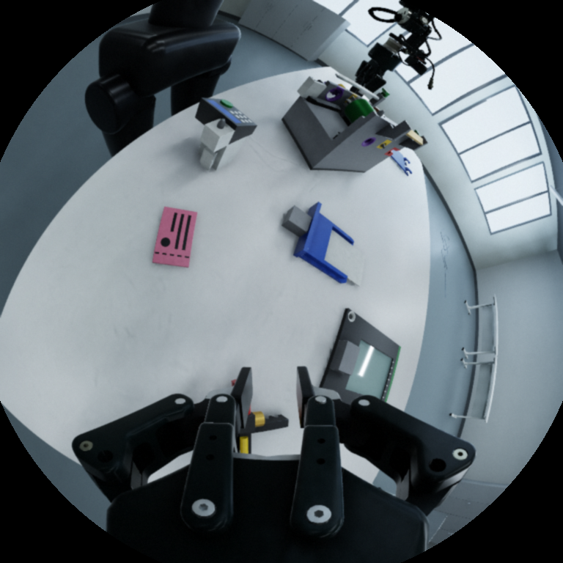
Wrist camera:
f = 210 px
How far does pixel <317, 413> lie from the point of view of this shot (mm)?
The camera is 71 mm from pixel <317, 413>.
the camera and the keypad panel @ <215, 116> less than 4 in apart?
Nope.
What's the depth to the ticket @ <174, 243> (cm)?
Maybe 17.1 cm.
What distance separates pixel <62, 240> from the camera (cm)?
11.5 cm or so.
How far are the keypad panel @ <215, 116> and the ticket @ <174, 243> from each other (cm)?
About 12.7 cm.
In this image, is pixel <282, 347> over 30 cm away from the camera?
Nope.
